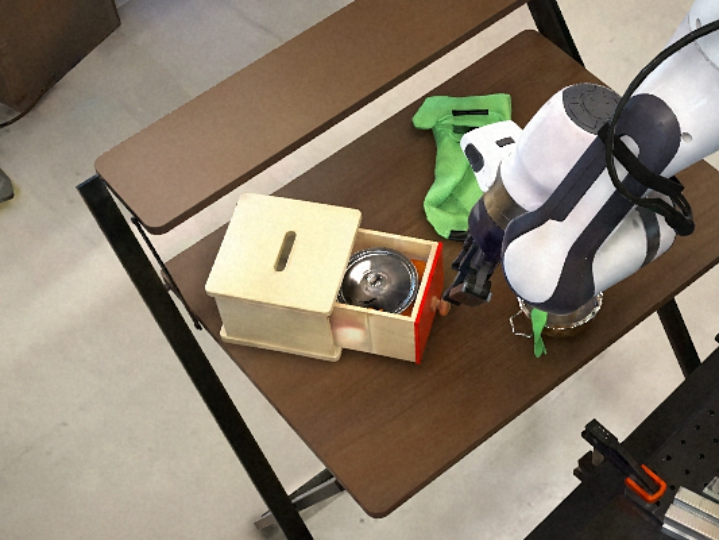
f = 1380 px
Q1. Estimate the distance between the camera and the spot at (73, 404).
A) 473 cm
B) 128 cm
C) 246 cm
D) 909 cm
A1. C) 246 cm

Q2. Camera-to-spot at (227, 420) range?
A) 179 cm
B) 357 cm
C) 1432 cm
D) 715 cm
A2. A) 179 cm

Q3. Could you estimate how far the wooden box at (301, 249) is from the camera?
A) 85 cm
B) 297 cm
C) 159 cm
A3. C) 159 cm

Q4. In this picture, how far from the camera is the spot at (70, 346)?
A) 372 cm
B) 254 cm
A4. B) 254 cm

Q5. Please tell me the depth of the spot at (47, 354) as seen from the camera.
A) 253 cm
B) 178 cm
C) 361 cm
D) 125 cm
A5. A) 253 cm

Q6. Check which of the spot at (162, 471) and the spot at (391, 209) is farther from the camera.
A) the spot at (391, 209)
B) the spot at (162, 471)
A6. B) the spot at (162, 471)

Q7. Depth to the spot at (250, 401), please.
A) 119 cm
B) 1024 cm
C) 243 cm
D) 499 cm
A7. C) 243 cm

